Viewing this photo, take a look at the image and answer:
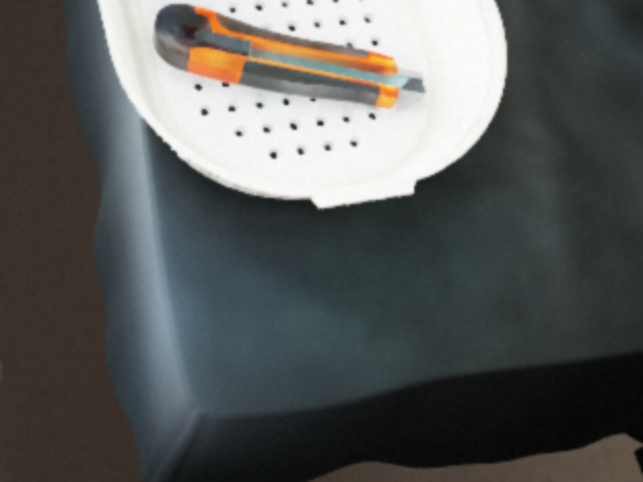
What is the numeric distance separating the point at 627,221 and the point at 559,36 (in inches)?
5.08

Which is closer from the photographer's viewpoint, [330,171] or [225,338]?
[225,338]

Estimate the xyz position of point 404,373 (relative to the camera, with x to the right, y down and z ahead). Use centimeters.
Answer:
(4.4, 7.0, 70.0)

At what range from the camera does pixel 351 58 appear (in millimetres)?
744

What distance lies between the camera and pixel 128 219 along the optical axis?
0.777m

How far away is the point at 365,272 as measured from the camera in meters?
0.718

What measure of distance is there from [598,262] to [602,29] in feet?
0.538

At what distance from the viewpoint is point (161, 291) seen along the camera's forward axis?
69.0cm

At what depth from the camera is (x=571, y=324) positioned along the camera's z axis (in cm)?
73.5

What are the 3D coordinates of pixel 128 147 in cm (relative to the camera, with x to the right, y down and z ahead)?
(-11.0, -5.4, 76.0)

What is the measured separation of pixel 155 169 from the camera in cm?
71.2

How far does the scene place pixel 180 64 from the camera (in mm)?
726

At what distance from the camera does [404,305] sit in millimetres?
716

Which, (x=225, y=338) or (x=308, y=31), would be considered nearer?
(x=225, y=338)

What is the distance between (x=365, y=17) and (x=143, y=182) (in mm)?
172

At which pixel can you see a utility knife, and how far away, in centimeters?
[275, 66], 73.0 centimeters

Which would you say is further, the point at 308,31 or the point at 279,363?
the point at 308,31

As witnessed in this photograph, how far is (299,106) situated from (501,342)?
0.573 ft
